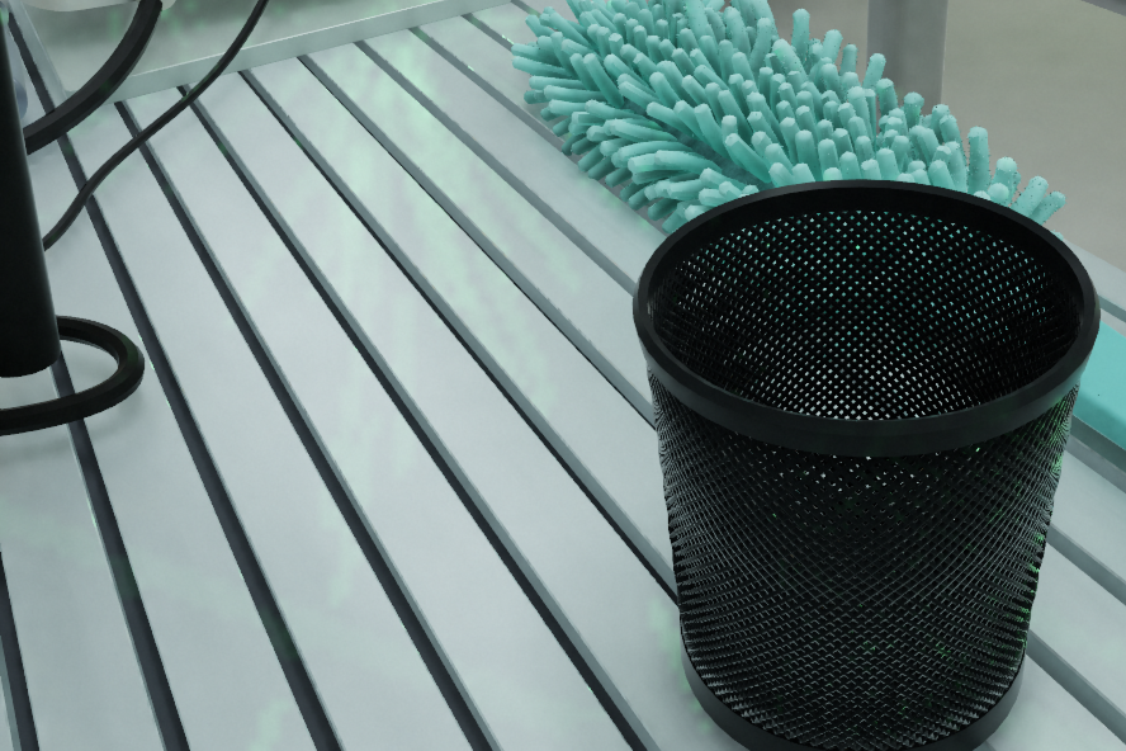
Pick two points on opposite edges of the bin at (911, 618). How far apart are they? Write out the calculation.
True span: about 7.4 cm
Edge pixels: (660, 464), (1062, 464)
Span in the image = 1062 - 660 = 402 px
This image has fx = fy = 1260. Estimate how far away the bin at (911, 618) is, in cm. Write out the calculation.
Depth = focal length * true span / span in the image = 1260 * 7.4 / 402 = 23.2 cm
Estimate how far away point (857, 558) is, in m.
0.223
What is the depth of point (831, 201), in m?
0.273
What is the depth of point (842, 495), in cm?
21.4
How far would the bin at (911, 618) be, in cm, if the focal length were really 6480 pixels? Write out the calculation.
Depth = focal length * true span / span in the image = 6480 * 7.4 / 402 = 119.3 cm
